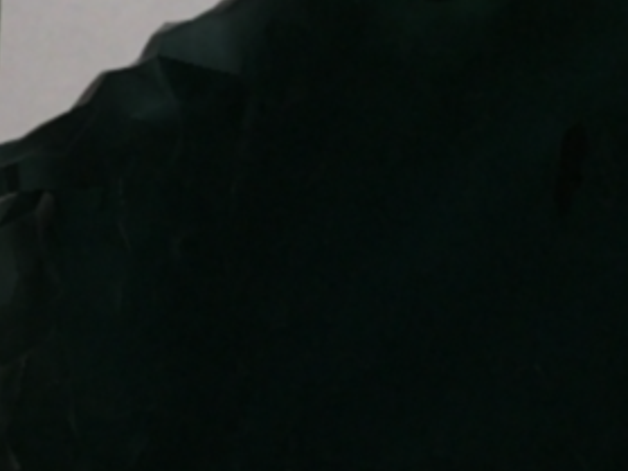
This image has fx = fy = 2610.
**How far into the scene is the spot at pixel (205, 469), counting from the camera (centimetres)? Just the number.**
51.8

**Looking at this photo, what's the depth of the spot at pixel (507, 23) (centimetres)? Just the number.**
48.2

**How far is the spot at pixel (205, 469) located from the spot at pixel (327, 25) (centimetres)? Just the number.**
9.9

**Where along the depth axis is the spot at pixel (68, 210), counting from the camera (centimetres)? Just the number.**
43.0

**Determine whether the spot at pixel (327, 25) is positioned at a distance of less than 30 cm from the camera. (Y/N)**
N

